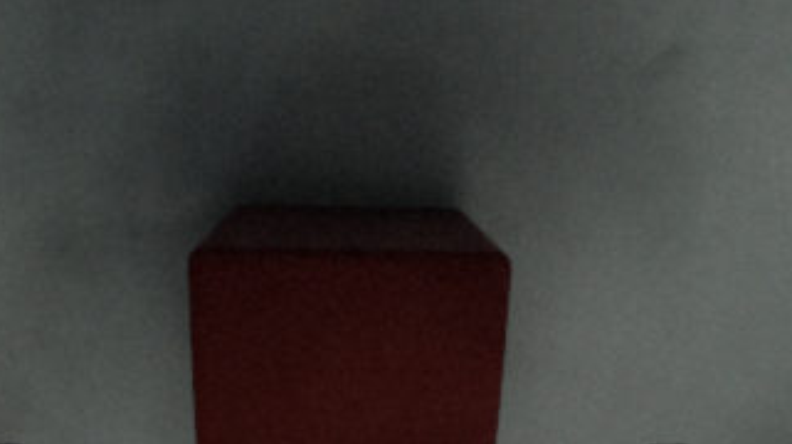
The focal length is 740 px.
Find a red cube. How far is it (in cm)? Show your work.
Location: (383, 314)
Edges: (192, 368), (502, 368)
Size in the image = 502 − 192 = 310 px
True size ≈ 4.9 cm
Distance = focal length × true size ÷ size in the image = 740 × 4.9 ÷ 310 = 11.7 cm
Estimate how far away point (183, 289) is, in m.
0.160
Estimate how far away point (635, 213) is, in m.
0.158
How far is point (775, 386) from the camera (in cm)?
16.7
